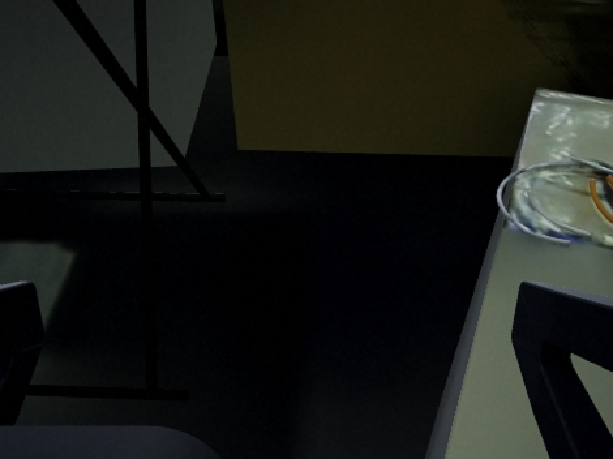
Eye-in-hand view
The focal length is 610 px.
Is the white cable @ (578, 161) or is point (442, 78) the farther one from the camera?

point (442, 78)

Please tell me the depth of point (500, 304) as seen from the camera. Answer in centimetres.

roughly 39.3 centimetres

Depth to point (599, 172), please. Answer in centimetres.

roughly 48.9 centimetres

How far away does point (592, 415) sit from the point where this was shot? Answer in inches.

roughly 4.2 inches

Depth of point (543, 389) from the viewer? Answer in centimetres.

roughly 11.3 centimetres

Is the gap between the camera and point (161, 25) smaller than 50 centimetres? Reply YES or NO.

NO

